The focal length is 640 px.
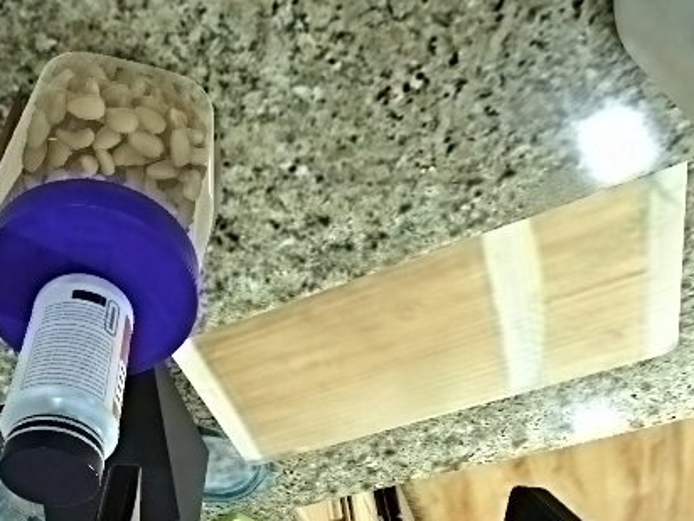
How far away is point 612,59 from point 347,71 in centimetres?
15.4

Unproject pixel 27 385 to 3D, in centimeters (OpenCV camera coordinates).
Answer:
(-12.7, 4.8, 23.2)

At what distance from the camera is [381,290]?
676mm

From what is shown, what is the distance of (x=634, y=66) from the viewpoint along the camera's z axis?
0.49 metres

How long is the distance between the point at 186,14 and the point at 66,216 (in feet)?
0.59

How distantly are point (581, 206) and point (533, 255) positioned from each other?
2.14 inches

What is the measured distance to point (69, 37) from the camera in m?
0.40

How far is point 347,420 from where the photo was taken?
78.2cm

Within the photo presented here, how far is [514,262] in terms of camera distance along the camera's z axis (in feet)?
2.25

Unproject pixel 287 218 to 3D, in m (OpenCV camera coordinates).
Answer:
(-0.050, -0.027, 0.502)

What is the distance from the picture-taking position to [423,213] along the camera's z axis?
1.710ft

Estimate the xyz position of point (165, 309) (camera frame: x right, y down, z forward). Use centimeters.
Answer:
(-9.2, 2.5, 31.7)

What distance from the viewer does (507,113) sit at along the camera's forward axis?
488 mm

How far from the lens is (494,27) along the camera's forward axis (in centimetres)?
45.4

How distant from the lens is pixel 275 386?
0.73 meters
